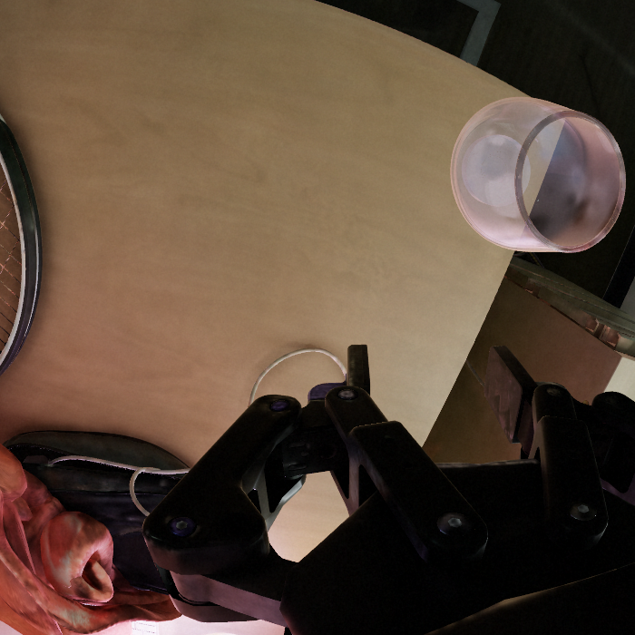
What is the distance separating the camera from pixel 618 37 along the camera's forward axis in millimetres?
886

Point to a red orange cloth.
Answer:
(52,574)

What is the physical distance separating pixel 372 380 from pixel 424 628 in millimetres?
291

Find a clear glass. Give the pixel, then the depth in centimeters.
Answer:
(560, 182), 26.5 centimeters

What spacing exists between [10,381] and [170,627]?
0.363 meters

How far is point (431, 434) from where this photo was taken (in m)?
0.811

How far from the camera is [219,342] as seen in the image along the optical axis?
318 millimetres

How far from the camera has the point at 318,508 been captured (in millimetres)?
391

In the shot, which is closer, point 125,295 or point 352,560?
point 352,560

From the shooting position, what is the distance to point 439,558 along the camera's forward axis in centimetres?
5.9

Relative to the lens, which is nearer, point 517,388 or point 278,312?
point 517,388

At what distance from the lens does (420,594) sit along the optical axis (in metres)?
0.059

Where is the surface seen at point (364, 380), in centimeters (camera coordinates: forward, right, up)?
(13.0, 1.4, -1.9)

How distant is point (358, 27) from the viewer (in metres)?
0.244

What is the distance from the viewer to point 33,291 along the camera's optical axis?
0.884 feet

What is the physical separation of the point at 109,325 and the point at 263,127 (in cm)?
18.1

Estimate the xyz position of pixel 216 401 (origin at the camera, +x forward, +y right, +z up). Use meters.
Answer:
(0.337, -0.081, -0.066)

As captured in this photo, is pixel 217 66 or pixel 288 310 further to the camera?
pixel 288 310

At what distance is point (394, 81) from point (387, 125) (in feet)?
0.104
